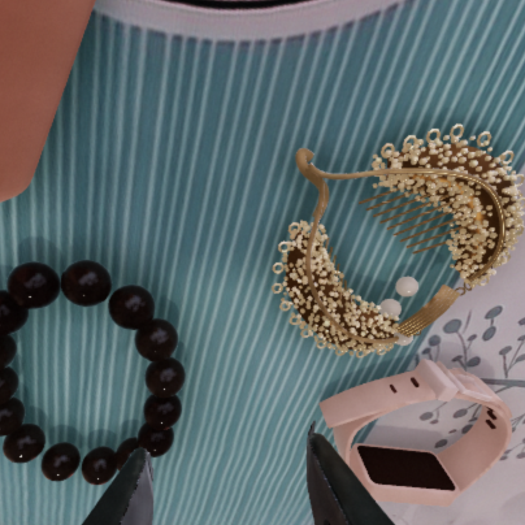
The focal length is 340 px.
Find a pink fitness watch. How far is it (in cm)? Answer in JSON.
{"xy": [378, 471], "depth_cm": 15.1}
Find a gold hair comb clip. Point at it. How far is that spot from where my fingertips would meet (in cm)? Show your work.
Where the fingertips would meet: pixel (229, 455), depth ≈ 9.8 cm
Gold hair comb clip: pixel (439, 165), depth ≈ 9.7 cm
Forward = object depth − fingertip depth = 9.7 − 9.8 = -0.1 cm
Right of the fingertips ≈ 5.9 cm
Down from the fingertips ≈ -8.2 cm
Distance = √(forward² + right² + down²) = √((-0.1)² + 5.9² + (-8.2)²) = 10.1 cm
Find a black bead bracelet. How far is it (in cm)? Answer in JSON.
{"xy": [21, 447], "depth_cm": 13.7}
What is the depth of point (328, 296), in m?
0.113
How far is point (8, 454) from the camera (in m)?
0.137
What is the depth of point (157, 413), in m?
0.131
